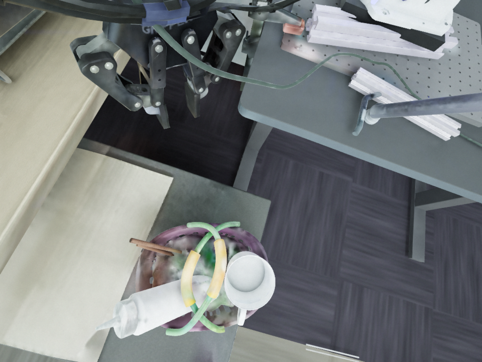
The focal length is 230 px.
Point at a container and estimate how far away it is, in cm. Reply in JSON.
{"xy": [181, 292], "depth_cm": 32.7}
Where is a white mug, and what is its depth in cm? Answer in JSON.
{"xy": [248, 275], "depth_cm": 38.8}
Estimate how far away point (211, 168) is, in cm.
111.3
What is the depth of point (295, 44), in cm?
44.1
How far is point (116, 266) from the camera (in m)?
0.438
